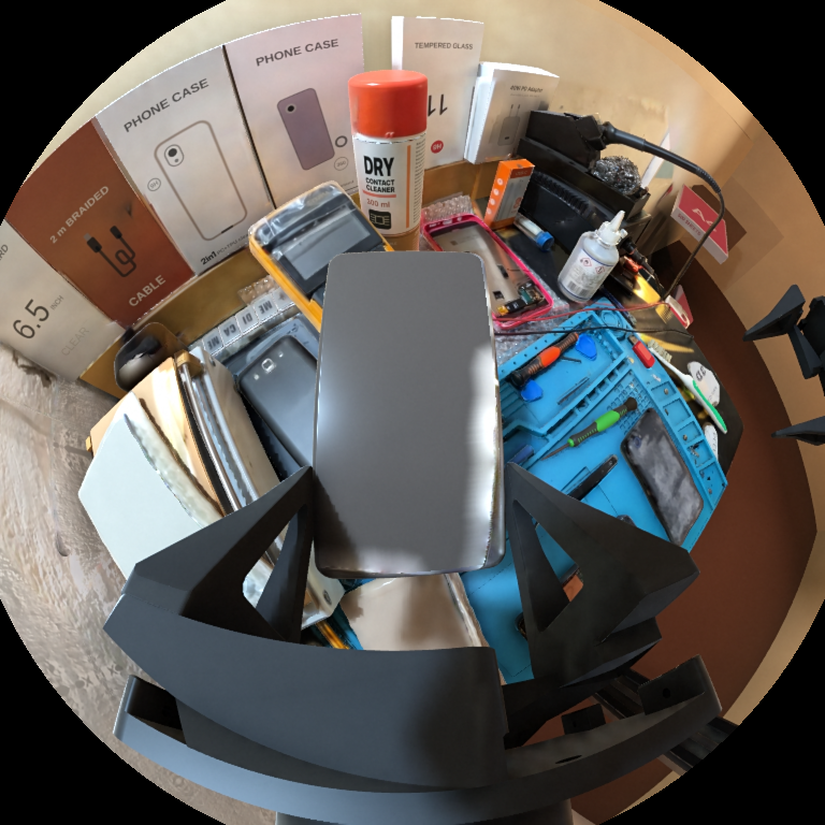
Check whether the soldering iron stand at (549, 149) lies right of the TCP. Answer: Yes
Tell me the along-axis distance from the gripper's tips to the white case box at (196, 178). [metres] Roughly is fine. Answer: The forward distance from the fingertips along the approach axis to the white case box at (196, 178) is 0.13 metres.
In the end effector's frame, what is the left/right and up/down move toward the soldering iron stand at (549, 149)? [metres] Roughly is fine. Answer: The alignment correction needed for the soldering iron stand at (549, 149) in the tool frame is 0.17 metres to the right and 0.22 metres up.
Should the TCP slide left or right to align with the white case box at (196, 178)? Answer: The white case box at (196, 178) lies to the gripper's left.
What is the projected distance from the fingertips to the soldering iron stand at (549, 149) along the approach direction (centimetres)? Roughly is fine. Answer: The approach depth from the fingertips to the soldering iron stand at (549, 149) is about 28 centimetres.
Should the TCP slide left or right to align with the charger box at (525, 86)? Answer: With respect to the fingers, the charger box at (525, 86) is located on the right.
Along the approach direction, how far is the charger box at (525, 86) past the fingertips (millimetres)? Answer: Along the tool axis, the charger box at (525, 86) sits beyond the tool tip by 246 millimetres.
